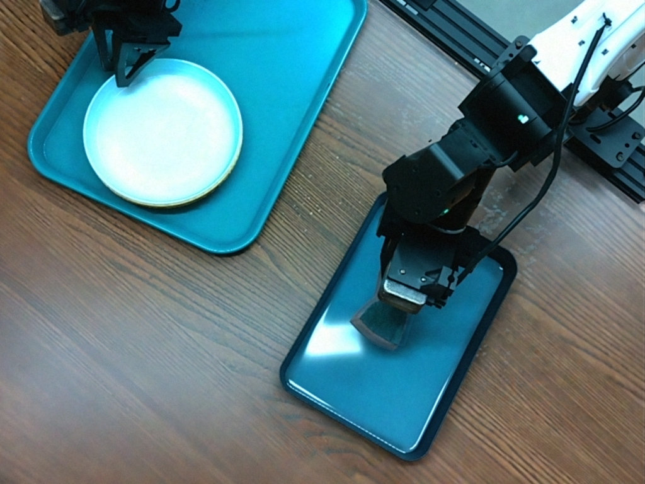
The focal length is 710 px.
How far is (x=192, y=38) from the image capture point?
2.973 ft

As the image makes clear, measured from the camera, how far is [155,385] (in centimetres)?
80.0

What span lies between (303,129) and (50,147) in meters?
0.308

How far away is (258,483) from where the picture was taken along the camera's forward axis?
78.2 centimetres

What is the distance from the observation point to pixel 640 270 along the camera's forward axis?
0.872 m

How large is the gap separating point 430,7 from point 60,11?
46.4 centimetres

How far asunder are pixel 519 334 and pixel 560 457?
0.144 meters

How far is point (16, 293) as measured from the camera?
81.5 cm

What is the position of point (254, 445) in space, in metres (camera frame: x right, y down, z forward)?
(-0.076, 0.227, 0.791)

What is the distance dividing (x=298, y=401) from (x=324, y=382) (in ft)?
0.121

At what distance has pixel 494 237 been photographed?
870 millimetres

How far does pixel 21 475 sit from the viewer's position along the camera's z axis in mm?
767

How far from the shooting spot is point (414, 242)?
0.662 meters

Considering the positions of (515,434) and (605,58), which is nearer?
(605,58)

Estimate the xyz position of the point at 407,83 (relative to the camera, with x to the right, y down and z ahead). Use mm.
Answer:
(109, -204, 915)

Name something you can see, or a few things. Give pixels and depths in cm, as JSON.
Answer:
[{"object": "white plate", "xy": [136, 142], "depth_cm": 84.7}]

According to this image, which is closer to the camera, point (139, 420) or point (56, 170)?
point (139, 420)
